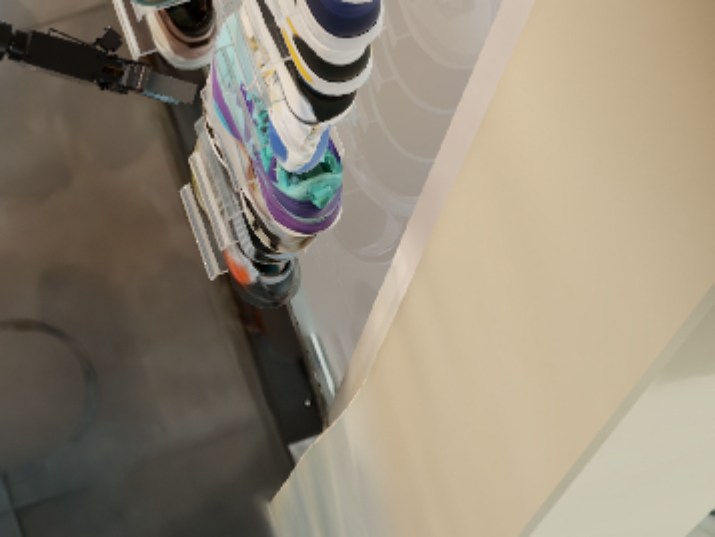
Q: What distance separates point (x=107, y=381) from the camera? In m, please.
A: 5.22
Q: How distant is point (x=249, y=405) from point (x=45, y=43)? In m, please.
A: 0.68
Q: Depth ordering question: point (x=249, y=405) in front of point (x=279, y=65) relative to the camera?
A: no
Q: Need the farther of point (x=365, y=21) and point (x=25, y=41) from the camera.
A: point (x=25, y=41)
